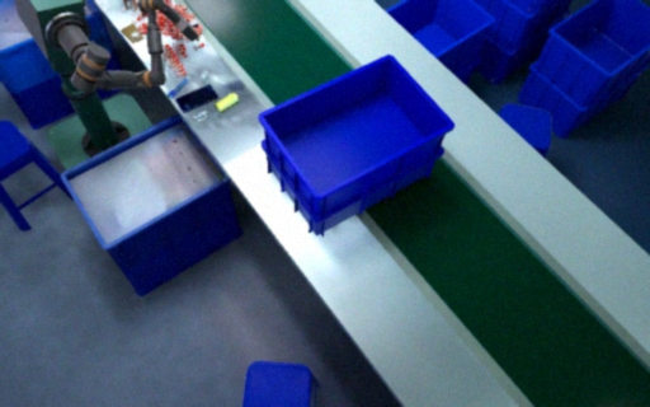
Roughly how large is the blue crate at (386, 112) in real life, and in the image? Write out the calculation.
Physical size ≈ 65.9 cm
Opposite edges: (278, 181), (431, 98)
Size in pixels = √((431 - 278)² + (181 - 98)²) = 174 px
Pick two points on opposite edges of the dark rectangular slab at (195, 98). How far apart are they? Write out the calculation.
Physical size ≈ 17.1 cm
Opposite edges: (179, 106), (214, 91)
Size in pixels = √((214 - 179)² + (106 - 91)²) = 38 px
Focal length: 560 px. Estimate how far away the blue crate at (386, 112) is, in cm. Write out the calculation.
Distance from the camera = focal length × physical size / size in pixels = 560 × 65.9 / 174 = 212.1 cm
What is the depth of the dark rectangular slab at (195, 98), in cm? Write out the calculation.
Distance from the camera = focal length × physical size / size in pixels = 560 × 17.1 / 38 = 252.0 cm
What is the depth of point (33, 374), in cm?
261.4
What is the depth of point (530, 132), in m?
2.835
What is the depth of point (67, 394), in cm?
257.6
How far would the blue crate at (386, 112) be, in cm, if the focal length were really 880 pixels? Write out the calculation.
Distance from the camera = focal length × physical size / size in pixels = 880 × 65.9 / 174 = 333.3 cm
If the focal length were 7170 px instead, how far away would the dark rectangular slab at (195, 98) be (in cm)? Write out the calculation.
Distance from the camera = focal length × physical size / size in pixels = 7170 × 17.1 / 38 = 3226.5 cm
